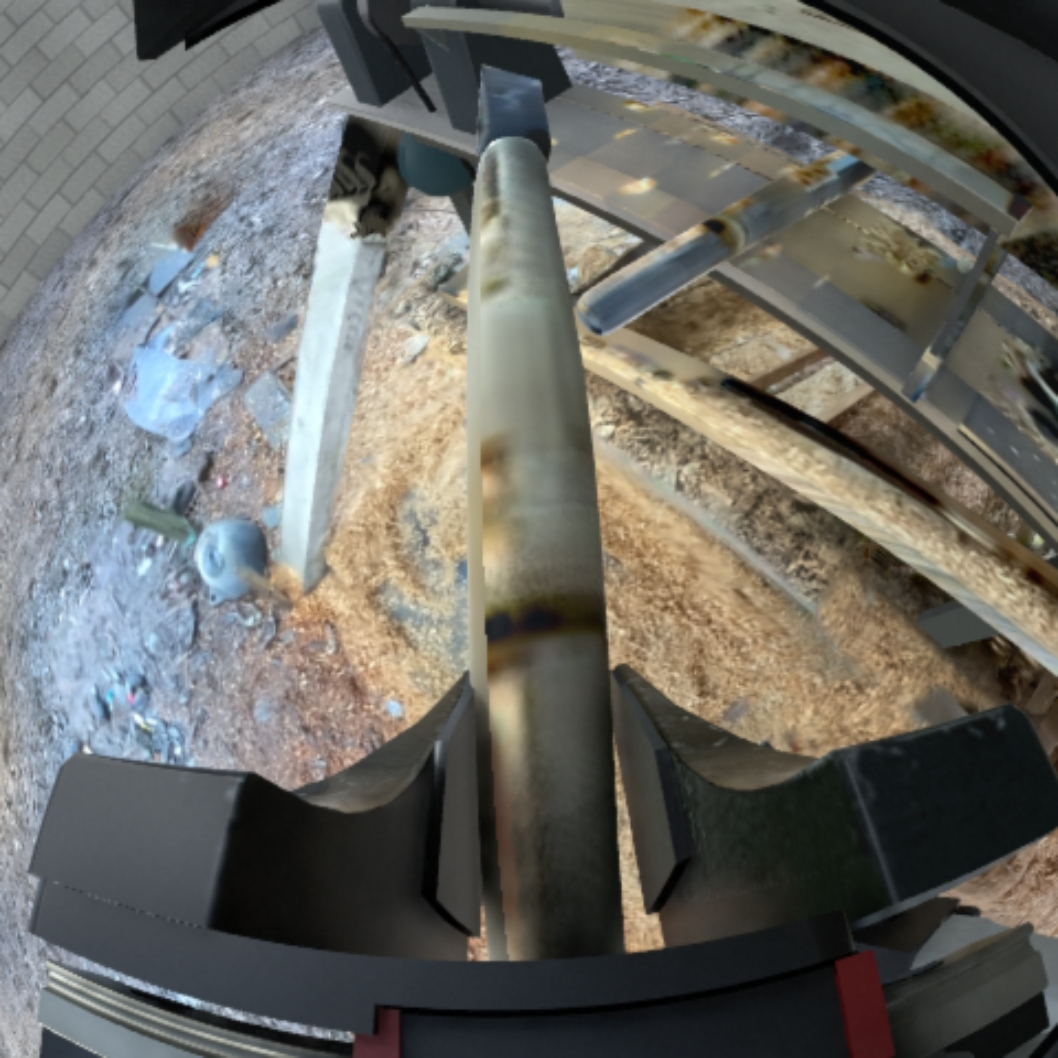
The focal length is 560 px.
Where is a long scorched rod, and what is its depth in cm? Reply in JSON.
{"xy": [525, 900], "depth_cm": 10.0}
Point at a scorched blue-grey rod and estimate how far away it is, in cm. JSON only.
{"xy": [635, 278], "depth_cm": 35.3}
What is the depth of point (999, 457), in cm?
30.6
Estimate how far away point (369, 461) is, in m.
1.33
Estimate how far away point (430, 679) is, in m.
1.09
